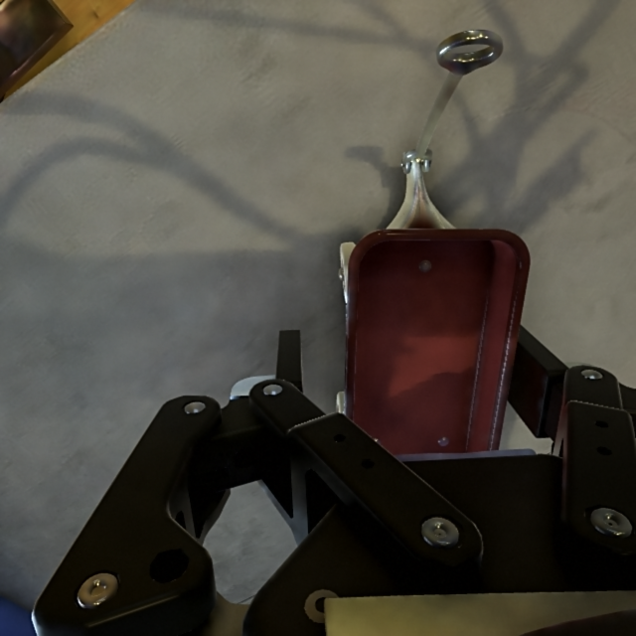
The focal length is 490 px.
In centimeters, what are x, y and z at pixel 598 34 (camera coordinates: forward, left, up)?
(15.2, -8.7, 8.8)

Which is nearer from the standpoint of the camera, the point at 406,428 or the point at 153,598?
the point at 153,598

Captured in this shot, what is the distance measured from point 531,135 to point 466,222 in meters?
0.03

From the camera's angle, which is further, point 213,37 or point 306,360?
point 306,360

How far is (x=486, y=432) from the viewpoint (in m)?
0.16

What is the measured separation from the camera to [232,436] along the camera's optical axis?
0.11 m

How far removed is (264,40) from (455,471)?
134 mm

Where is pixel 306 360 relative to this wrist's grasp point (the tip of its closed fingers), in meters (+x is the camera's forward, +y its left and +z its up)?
(0.018, 0.031, -0.007)

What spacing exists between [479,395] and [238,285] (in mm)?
92

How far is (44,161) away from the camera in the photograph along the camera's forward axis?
0.16 m

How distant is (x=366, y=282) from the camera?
0.15 m

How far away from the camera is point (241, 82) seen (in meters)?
0.15

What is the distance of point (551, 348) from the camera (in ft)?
0.63

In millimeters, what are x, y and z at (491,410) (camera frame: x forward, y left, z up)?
(155, -55, -29)

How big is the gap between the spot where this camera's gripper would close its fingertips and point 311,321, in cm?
3.2

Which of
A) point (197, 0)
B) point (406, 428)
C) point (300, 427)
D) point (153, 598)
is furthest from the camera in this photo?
point (406, 428)

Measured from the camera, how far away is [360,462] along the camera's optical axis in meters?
0.09

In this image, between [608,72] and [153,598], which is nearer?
[153,598]

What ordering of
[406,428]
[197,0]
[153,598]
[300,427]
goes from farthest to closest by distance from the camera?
[406,428] > [197,0] > [300,427] > [153,598]

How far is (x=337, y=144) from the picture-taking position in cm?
16.1

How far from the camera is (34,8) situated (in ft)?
2.24

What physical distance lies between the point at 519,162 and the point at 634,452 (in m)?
0.11

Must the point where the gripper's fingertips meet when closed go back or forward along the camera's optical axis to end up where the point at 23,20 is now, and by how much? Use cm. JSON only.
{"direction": "forward", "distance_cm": 51.4}

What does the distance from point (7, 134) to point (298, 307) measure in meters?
0.11

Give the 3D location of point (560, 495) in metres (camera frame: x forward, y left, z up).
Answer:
(0.088, -0.043, -0.032)

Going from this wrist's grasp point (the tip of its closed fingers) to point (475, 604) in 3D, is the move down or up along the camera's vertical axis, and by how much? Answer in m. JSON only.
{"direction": "down", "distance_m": 0.028}
